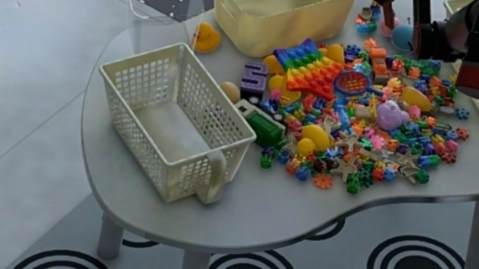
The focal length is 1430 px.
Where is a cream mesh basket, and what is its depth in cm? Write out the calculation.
Position in the image: (172, 130)
Opposite edges: (131, 151), (221, 89)
Apparent span = √((221 - 131)² + (151 - 89)²) = 109 px
True span ≈ 16.9 cm
Distance from the camera = focal length · true span / apparent span = 1430 · 16.9 / 109 = 221.7 cm
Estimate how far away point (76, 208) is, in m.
2.762
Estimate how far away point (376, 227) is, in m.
2.837
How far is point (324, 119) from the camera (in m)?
2.343
